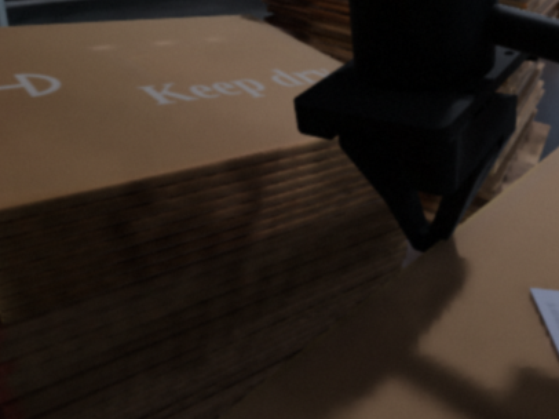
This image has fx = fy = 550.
The camera sees the flat brown mailer box located at (53, 99) at a depth of 0.33 m.
The flat brown mailer box located at (53, 99) lies at a distance from the surface at (430, 415) of about 0.27 m.
The nearer to the camera, of the surface at (380, 204) and the surface at (430, 415), is the surface at (430, 415).
The surface at (302, 182) is at a depth of 0.34 m.
For the surface at (303, 21) versus the surface at (285, 407), the deeper object is the surface at (303, 21).
The estimated depth of the surface at (457, 24) from the camera is 0.19 m.
The distance from the camera to the surface at (481, 149) comes out to 0.21 m.
Taking depth into account, the surface at (380, 204) and the surface at (303, 21) are 0.26 m apart.
